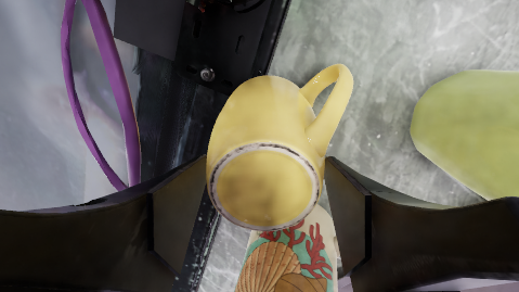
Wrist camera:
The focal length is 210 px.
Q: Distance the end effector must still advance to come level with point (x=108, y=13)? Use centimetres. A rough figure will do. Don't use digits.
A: fourteen centimetres
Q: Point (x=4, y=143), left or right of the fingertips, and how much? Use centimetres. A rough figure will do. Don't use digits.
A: thirty-six centimetres left
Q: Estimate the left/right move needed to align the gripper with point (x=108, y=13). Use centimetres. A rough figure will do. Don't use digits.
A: fifteen centimetres left
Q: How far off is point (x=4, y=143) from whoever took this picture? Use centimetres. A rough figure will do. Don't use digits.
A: twenty-eight centimetres
